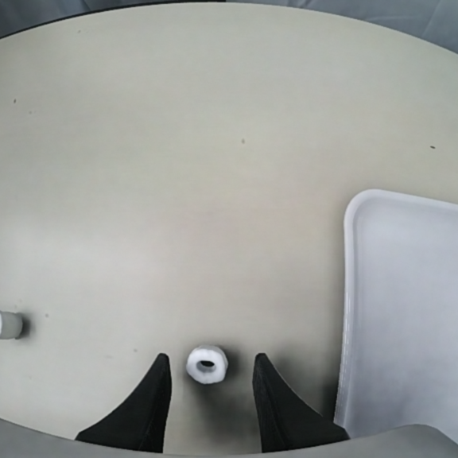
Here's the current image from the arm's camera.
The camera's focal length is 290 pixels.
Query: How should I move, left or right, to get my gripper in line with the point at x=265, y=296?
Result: right
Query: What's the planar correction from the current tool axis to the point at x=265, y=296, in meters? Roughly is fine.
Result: right: 0.03m, then up: 0.02m
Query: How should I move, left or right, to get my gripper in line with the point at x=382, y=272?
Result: right
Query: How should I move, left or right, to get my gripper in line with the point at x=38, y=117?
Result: left
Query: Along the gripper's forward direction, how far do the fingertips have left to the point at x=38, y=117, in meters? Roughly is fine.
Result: around 0.13m
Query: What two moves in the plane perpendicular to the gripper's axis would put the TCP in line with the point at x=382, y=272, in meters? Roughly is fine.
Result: right: 0.11m, then up: 0.03m
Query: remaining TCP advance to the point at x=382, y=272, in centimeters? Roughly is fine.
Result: around 4cm
